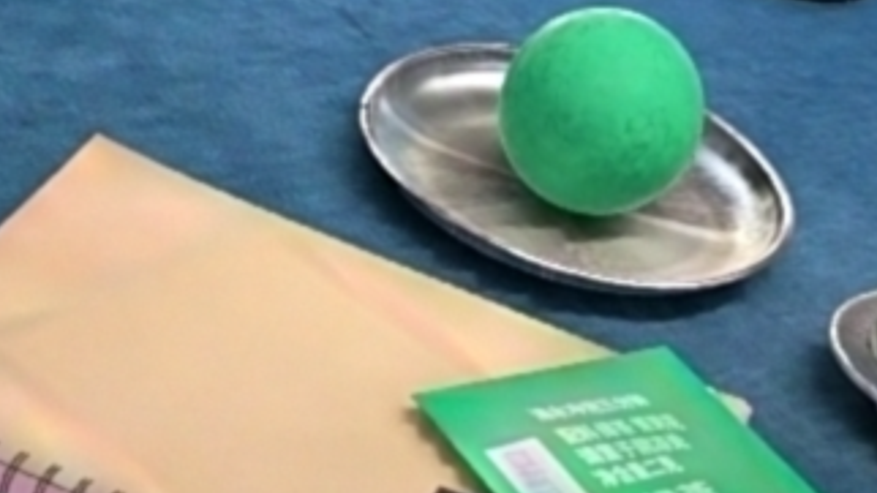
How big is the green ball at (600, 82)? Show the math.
Real size ≈ 6.2 cm
Opposite edges: (600, 8), (600, 214)
Size in the image = 214 − 8 = 206 px
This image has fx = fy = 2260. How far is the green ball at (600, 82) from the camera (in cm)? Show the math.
Depth = focal length × real size ÷ size in the image = 2260 × 6.2 ÷ 206 = 68.0 cm
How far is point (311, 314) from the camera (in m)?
0.604
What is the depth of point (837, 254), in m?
0.721
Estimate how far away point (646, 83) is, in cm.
66.3
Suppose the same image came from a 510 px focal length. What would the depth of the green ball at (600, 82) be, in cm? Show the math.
Depth = focal length × real size ÷ size in the image = 510 × 6.2 ÷ 206 = 15.3 cm
